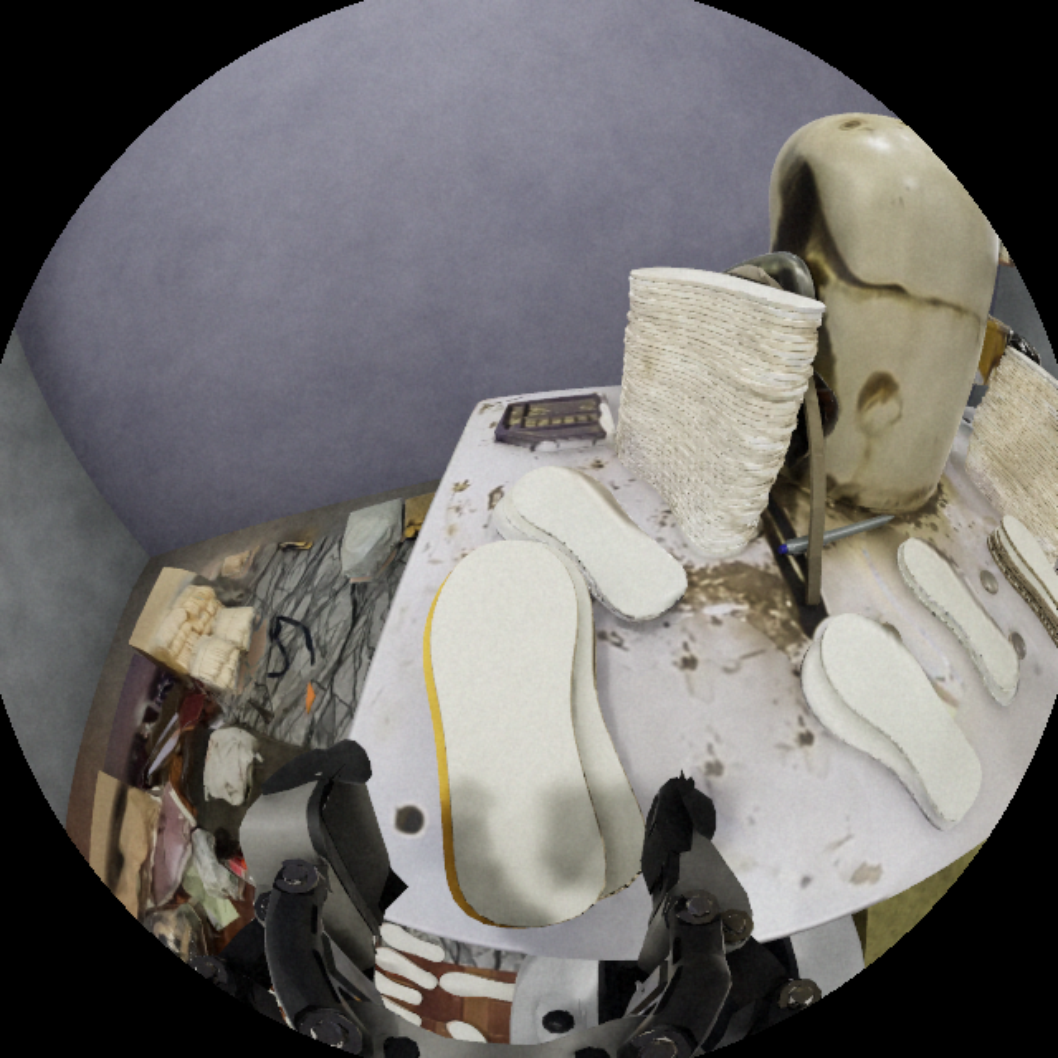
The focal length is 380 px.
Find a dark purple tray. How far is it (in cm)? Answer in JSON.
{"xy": [582, 420], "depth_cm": 39.8}
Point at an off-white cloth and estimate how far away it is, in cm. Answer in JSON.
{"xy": [230, 766], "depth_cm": 71.8}
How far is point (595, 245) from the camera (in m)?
1.048
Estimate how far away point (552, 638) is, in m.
0.169
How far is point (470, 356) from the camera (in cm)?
131.7
